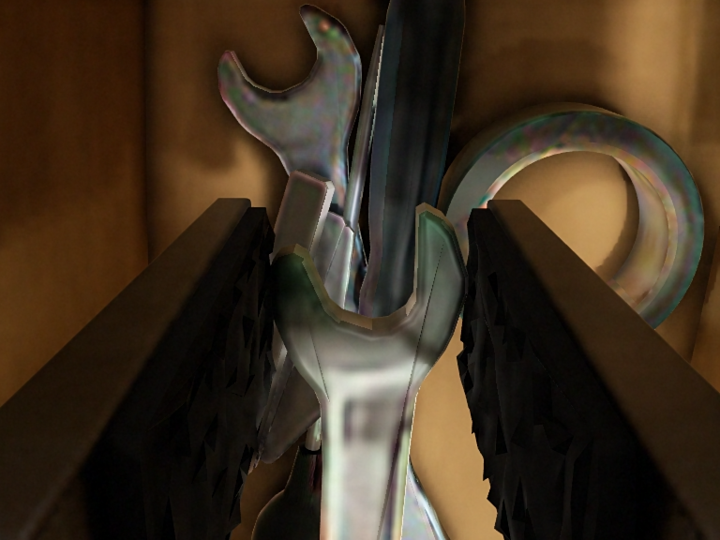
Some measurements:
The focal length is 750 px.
hey which is further back, the silver open-ended wrench seen at (346, 352) or the open end wrench seen at (320, 148) -> The open end wrench is the farther one.
hey which is further back, the surface at (299, 370) or the surface at (289, 80) -> The surface at (289, 80) is the farther one.
hey which is further back, the surface at (285, 126) or the surface at (234, 263) -> The surface at (285, 126) is the farther one.
hey which is further back, the surface at (255, 453) or the surface at (430, 246) -> The surface at (255, 453) is the farther one.
Checking: how far is the surface at (208, 99) from my camera right now? Answer in centimetres. -> The depth is 15cm.
how far the silver open-ended wrench seen at (346, 352) from the open end wrench seen at (320, 148)
Answer in centimetres. -> Straight line: 7cm.
